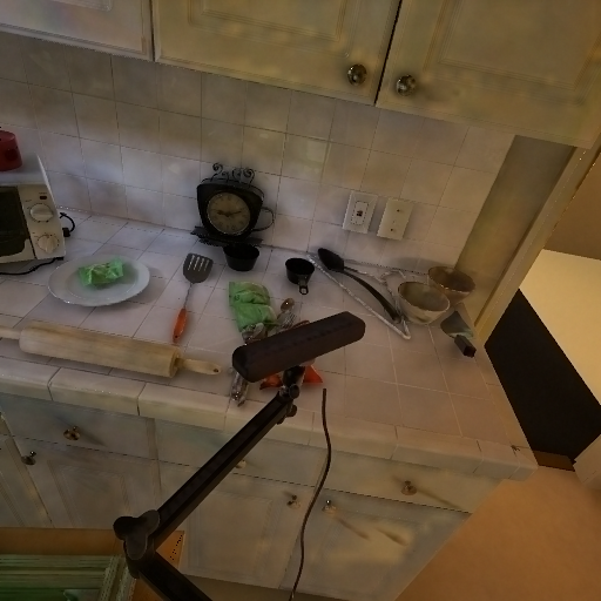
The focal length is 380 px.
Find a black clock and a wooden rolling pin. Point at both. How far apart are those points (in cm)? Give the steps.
Black clock: pixel (220, 206), depth ≈ 105.3 cm
Wooden rolling pin: pixel (96, 344), depth ≈ 68.2 cm
Difference in the image plane ≈ 36.8 cm
Depth difference = 105.3 − 68.2 = 37.1 cm
Straight-line distance = √(difference in the image plane² + depth difference²) = √(36.8² + 37.1²) = 52.3 cm
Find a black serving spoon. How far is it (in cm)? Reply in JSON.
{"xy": [323, 254], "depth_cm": 115.7}
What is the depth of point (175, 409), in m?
0.673
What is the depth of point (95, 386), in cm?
67.2
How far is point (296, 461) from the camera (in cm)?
75.5
